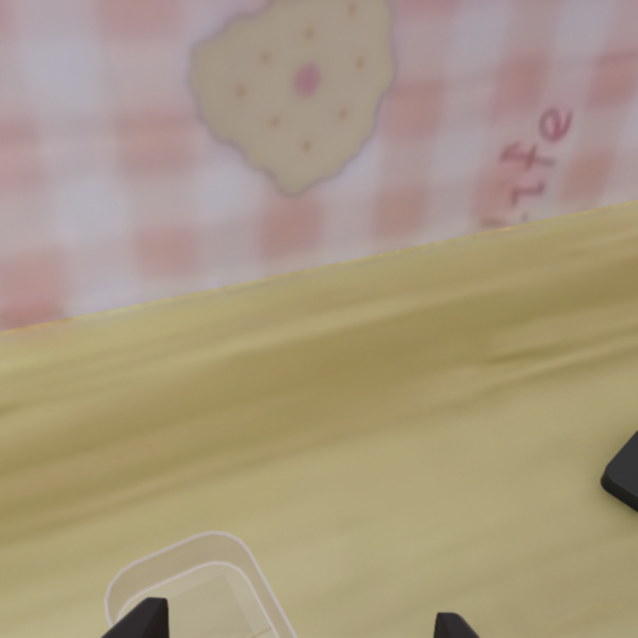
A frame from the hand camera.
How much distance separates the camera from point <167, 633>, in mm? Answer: 104 mm
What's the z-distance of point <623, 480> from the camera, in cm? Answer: 22.0 cm
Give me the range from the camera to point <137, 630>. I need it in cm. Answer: 9.0 cm
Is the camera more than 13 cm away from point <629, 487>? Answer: Yes
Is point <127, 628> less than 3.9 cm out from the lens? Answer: No
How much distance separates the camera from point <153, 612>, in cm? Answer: 9.6 cm
